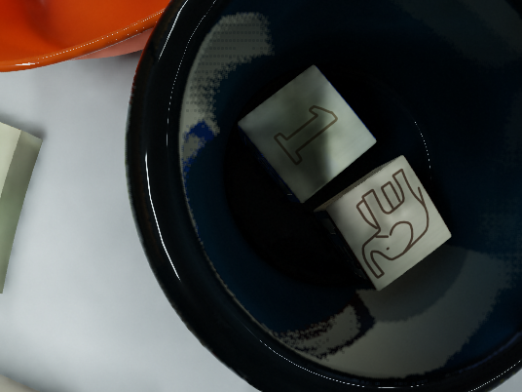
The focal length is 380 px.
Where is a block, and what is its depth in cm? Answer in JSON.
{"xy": [305, 141], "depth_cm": 10.7}
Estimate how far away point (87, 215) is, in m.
0.152
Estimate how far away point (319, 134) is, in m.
0.107
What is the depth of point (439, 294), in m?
0.095
